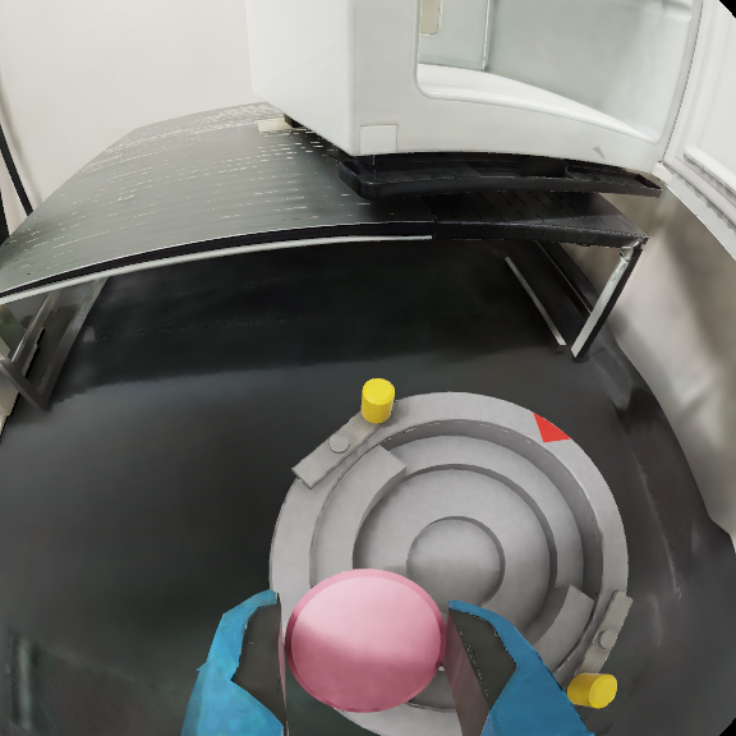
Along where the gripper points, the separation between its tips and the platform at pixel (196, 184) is 0.116 meters.
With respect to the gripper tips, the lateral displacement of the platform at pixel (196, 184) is 0.129 meters left.
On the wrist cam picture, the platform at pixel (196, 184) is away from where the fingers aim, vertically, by 0.261 meters up.
